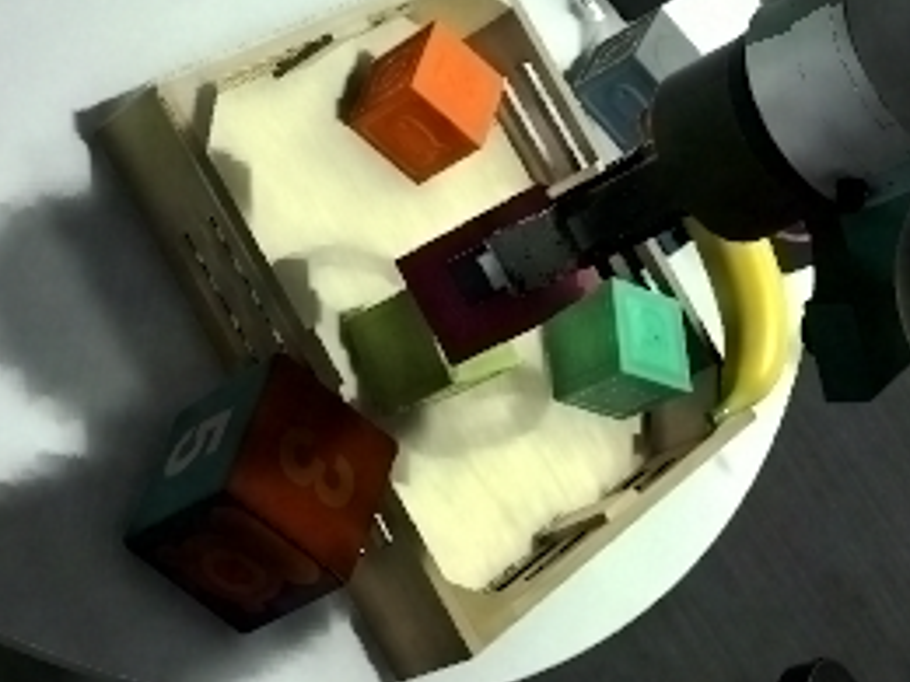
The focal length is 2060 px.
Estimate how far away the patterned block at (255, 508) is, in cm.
90.2
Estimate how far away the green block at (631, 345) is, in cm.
110.6
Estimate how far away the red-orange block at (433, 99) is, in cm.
108.9
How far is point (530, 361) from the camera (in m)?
1.104
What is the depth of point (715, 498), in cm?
116.3
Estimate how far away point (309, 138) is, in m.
1.066
